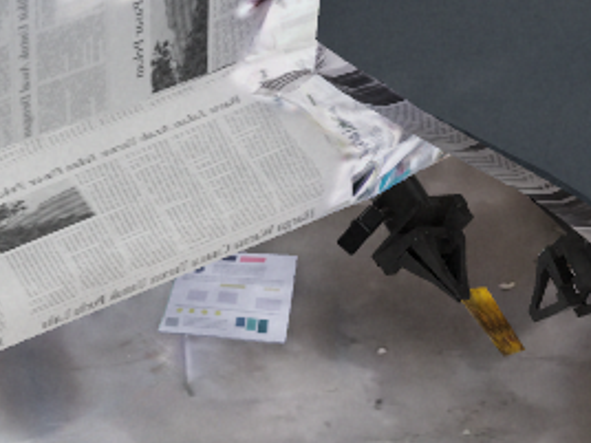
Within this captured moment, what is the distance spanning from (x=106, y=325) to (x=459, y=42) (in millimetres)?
869

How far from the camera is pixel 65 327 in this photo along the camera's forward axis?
182.07 inches

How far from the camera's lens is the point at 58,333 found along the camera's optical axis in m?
4.617

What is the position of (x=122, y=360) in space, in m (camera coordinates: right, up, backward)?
(-0.191, -0.153, -4.577)

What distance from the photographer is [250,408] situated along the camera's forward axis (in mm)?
4504

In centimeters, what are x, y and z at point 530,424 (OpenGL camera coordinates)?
(25.2, -21.7, -446.0)

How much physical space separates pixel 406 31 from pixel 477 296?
0.530 m

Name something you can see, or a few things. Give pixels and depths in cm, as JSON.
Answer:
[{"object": "thin rectangular panel", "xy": [486, 303], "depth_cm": 437.9}, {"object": "crumpled newspaper", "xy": [400, 166], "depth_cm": 408.1}, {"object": "printed card", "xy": [261, 305], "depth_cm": 462.9}]

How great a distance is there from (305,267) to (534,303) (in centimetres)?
46.4

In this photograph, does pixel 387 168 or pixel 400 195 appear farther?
pixel 400 195

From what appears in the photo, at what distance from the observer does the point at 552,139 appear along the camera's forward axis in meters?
3.819

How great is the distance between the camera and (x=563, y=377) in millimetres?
4514

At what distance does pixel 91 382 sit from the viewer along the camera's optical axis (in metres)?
4.552

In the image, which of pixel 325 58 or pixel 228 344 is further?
pixel 228 344

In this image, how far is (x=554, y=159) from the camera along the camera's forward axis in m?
3.827

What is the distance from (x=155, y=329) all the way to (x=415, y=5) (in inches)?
32.53

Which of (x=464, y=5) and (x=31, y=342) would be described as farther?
(x=31, y=342)

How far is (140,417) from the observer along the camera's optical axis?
14.775 feet
